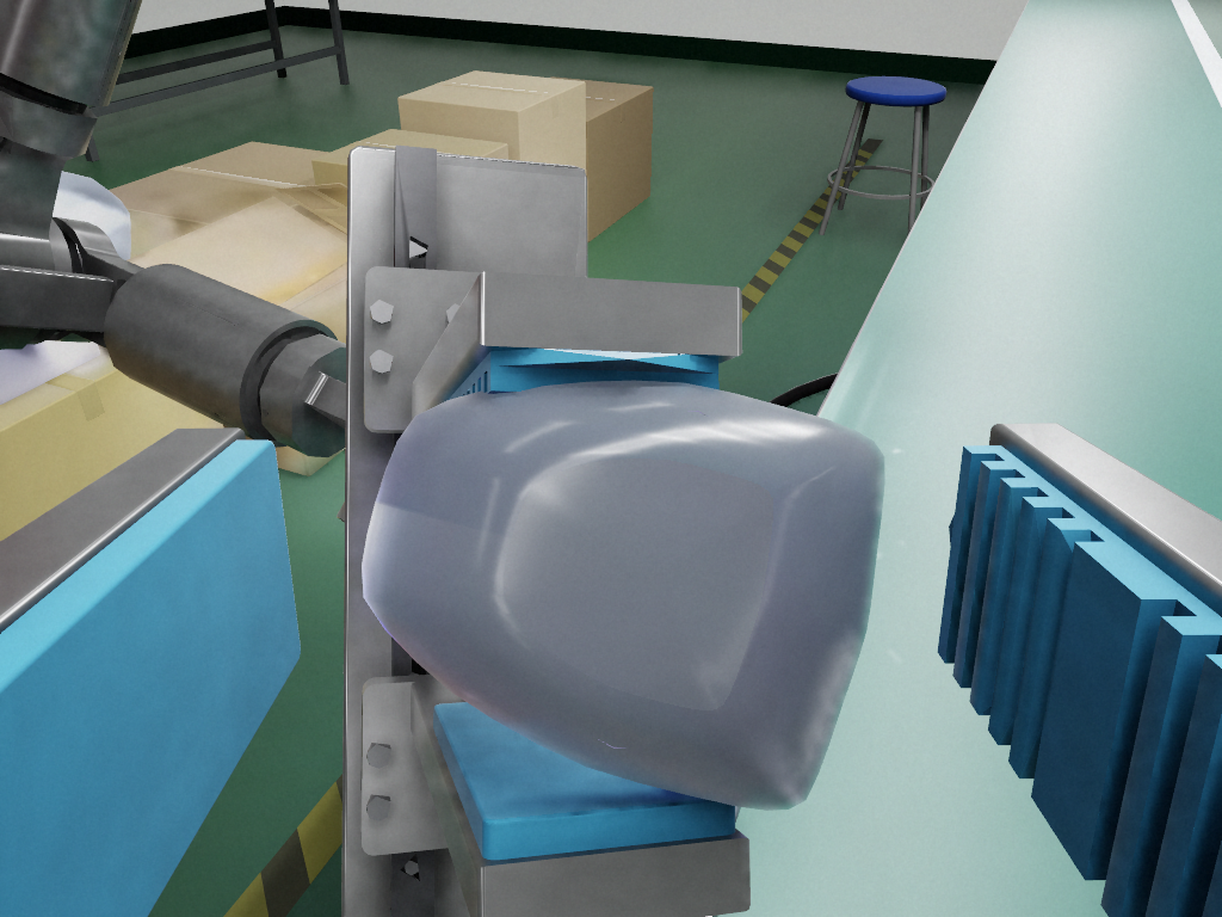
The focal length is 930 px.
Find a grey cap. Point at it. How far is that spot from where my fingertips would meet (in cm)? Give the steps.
Where the fingertips would meet: at (619, 548), depth ≈ 8.4 cm
Grey cap: at (680, 576), depth ≈ 6.9 cm
Forward = object depth - fingertip depth = 6.9 - 8.4 = -1.5 cm
Right of the fingertips ≈ 0.4 cm
Down from the fingertips ≈ 0.1 cm
Straight-line distance = √(forward² + right² + down²) = √((-1.5)² + 0.4² + 0.1²) = 1.6 cm
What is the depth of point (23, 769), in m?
0.045
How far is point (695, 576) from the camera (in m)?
0.069
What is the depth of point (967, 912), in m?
0.357
